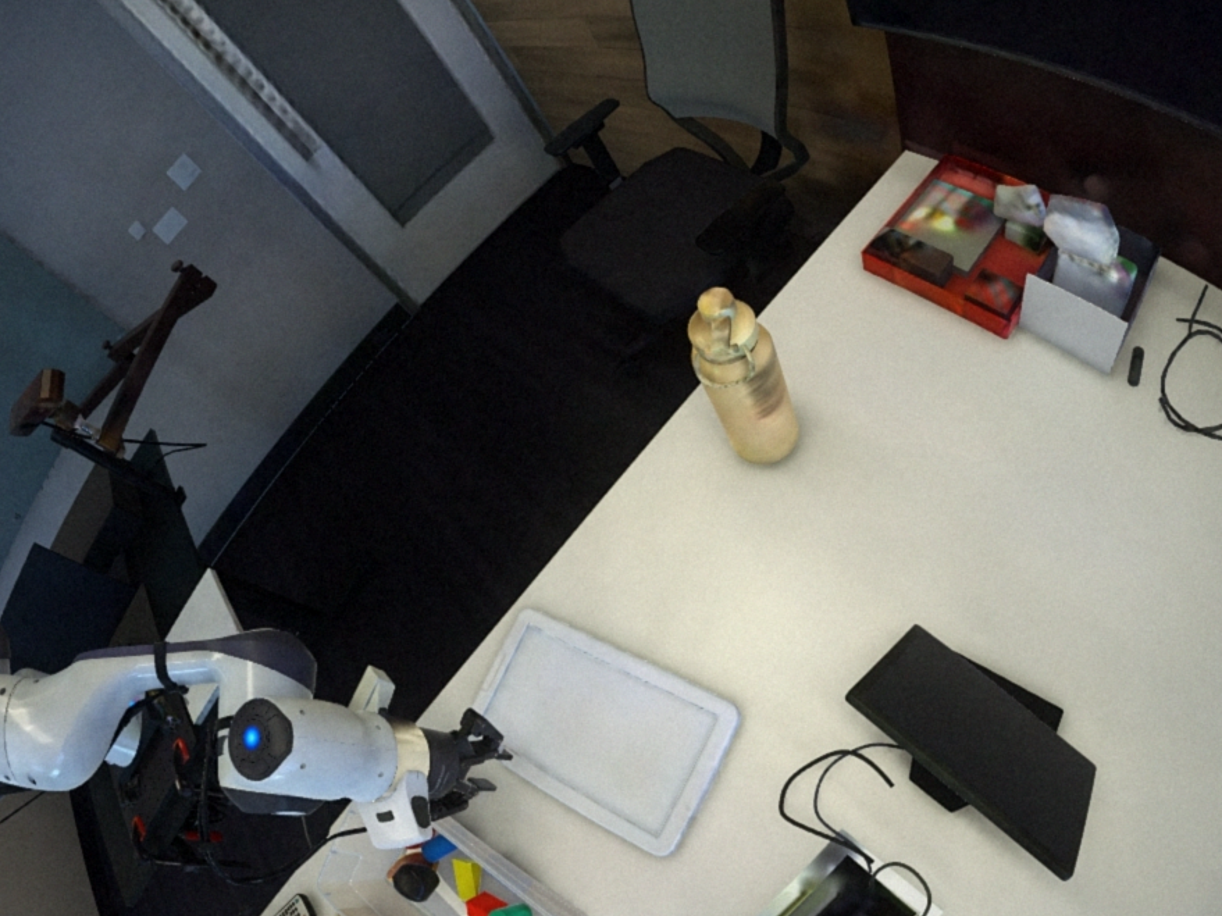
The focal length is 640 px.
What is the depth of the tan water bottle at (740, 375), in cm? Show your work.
Physical size ≈ 8.9 cm
Endpoints: (706, 393), (778, 357)
Apparent size = √((778 − 706)² + (393 − 357)²) = 80 px
Distance from the camera = focal length × physical size ÷ apparent size = 640 × 8.9 ÷ 80 = 71.2 cm
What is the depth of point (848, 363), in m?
0.81
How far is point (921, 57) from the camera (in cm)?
74.1
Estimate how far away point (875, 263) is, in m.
0.83
